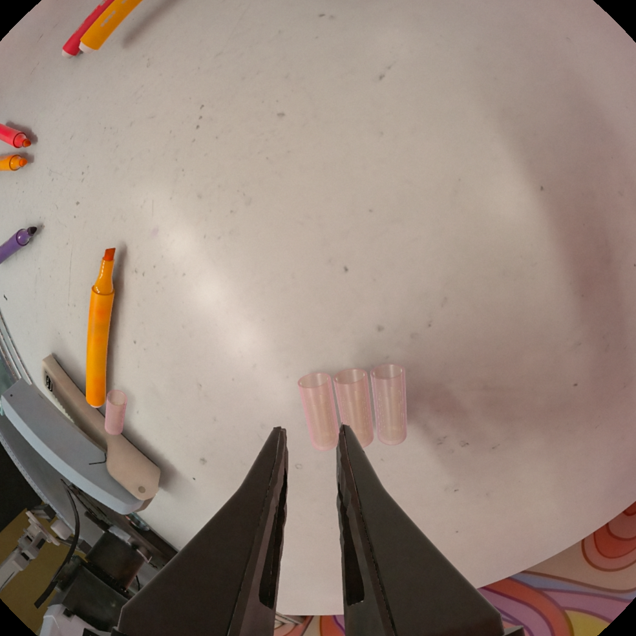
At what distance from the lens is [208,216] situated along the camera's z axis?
0.409 feet

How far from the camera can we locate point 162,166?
121mm

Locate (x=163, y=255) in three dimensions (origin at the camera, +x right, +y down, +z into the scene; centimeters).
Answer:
(-8.0, -3.2, 13.4)

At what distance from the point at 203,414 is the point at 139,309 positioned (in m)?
0.073

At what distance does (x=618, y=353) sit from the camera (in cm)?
10.4

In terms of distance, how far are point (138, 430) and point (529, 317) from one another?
0.846 feet

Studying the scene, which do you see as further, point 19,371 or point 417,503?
point 19,371

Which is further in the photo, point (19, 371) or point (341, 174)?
point (19, 371)

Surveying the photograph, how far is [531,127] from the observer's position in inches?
3.41

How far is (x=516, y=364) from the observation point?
119 mm

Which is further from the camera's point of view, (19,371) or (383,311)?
(19,371)

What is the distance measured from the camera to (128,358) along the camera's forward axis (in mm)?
159

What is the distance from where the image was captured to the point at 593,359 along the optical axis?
10.9cm

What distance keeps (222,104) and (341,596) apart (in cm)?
43.0

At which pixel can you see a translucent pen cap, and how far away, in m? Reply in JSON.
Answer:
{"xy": [116, 421], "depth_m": 0.163}

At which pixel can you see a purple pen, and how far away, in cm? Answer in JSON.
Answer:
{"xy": [15, 245], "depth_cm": 14.2}

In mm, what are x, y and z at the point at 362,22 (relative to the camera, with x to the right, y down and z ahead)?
(21, -138, 85)

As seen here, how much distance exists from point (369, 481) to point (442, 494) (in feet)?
0.422

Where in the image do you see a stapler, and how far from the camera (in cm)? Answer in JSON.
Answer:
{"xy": [106, 465], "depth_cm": 15.5}

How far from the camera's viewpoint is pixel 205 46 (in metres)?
0.097
